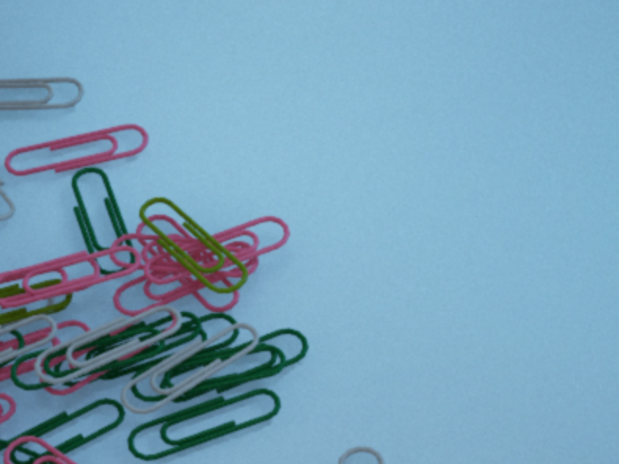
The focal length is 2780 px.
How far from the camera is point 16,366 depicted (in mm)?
503

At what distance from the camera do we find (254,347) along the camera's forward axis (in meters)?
0.504

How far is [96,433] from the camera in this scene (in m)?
0.498

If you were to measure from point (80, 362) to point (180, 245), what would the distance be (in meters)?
0.034

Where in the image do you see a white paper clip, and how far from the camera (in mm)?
(46,82), 557 mm

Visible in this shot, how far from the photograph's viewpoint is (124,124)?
54.8 centimetres

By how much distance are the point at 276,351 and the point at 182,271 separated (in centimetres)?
2.6

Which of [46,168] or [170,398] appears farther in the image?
[46,168]

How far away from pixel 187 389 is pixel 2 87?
0.298 feet

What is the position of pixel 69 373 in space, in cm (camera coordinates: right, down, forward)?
(-4.3, 2.5, 50.1)

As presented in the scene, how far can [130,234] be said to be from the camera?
0.524 meters

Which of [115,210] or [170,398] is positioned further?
[115,210]

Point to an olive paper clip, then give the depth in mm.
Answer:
[144,206], 523 mm

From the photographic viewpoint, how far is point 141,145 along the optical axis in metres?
0.544

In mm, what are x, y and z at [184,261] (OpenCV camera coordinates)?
(-23, 5, 513)

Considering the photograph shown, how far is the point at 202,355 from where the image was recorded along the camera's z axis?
506 millimetres

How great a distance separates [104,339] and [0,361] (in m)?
0.019

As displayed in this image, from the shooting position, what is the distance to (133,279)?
1.702ft
